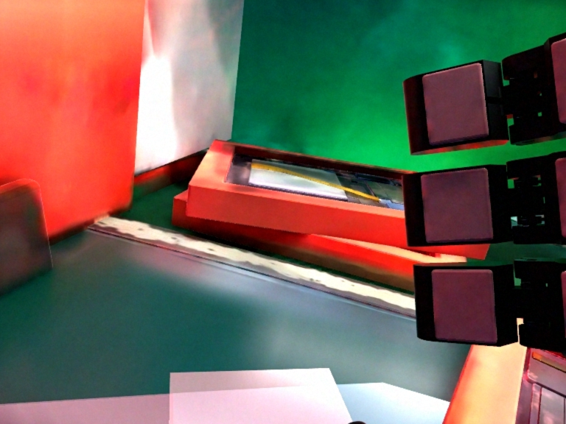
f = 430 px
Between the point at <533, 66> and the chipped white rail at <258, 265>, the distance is 33 centimetres.
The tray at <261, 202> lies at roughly 43 centimetres from the camera.
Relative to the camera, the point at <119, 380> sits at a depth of 27 centimetres.
